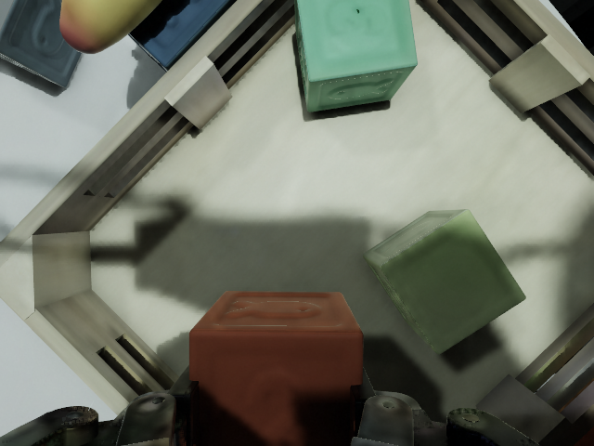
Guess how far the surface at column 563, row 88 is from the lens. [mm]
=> It's 182 mm away.
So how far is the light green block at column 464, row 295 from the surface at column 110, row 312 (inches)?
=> Around 8.3 in.
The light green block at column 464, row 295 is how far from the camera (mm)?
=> 171 mm, roughly.
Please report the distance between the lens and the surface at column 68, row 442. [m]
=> Estimated at 0.079 m.
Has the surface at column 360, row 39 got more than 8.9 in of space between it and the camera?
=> No
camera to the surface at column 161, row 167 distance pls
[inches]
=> 8.8 in or so.
